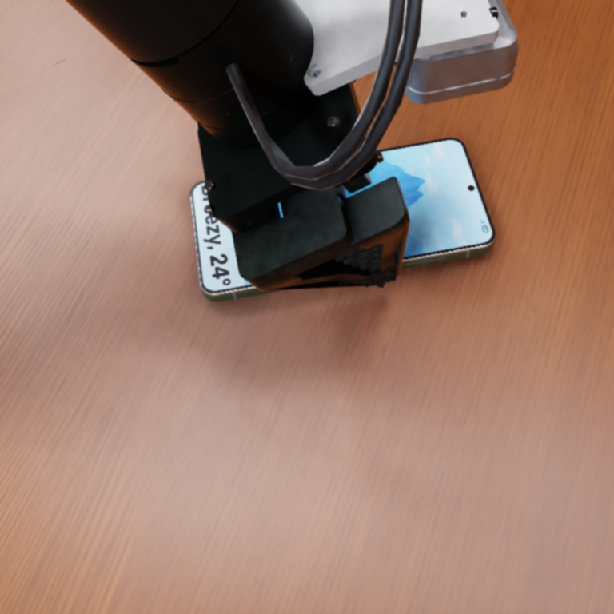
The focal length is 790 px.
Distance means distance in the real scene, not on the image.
Distance between the point at 189,274 and the point at 422,105 please -> approx. 161 mm
Estimate the distance between the camera and the point at 82,292. -> approx. 396 mm
How far is the point at 85,312 from the point at 214,516? -> approx. 123 mm
The point at 82,292 is how far from the point at 205,3? -> approx. 195 mm
In this picture, how far from the camera is the point at 214,516? -> approx. 340 mm
nearer the camera? the point at 85,312 or the point at 268,48 -> the point at 268,48
